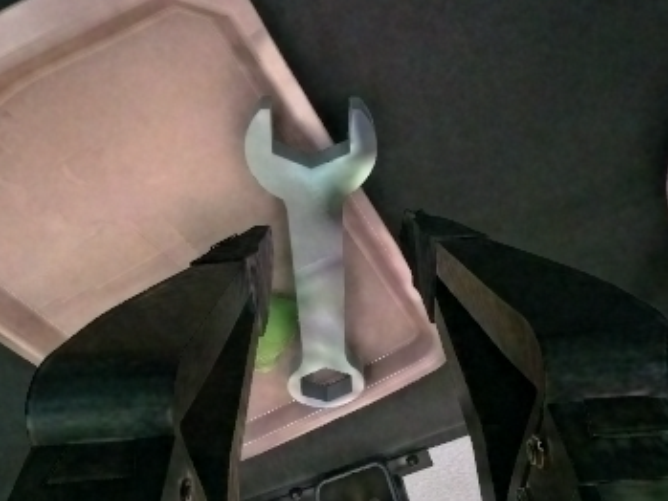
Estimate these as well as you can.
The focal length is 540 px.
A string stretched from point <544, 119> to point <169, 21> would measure 142 mm.
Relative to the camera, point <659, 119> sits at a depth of 220 mm.
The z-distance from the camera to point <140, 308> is 93 mm.
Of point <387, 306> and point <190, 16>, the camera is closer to point <190, 16>.
